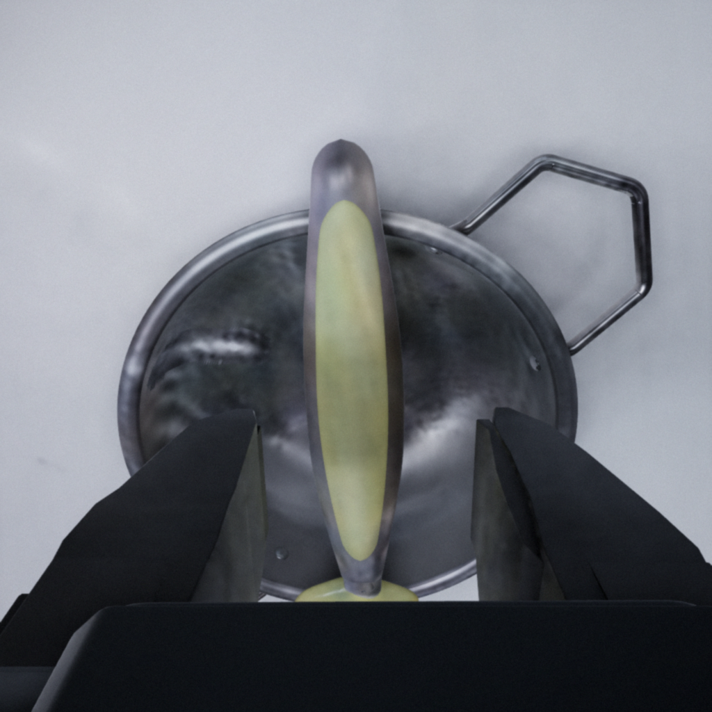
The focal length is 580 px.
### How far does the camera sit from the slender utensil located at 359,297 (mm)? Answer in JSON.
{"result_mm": 103}

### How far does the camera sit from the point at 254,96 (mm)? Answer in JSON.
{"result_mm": 125}

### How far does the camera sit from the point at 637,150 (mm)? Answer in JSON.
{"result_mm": 130}

